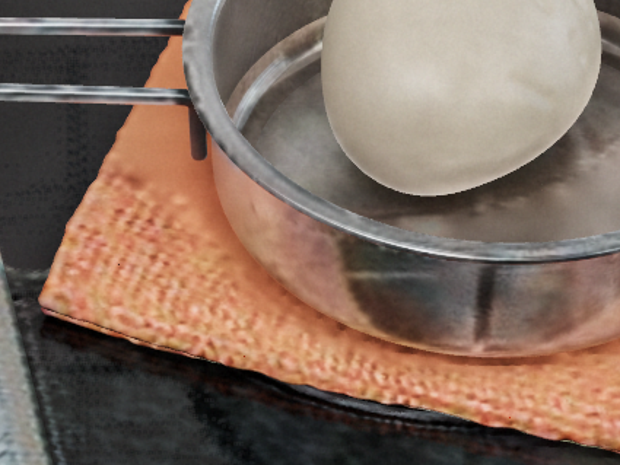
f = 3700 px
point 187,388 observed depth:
0.580m
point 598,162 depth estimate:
0.615m
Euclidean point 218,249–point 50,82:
0.056m
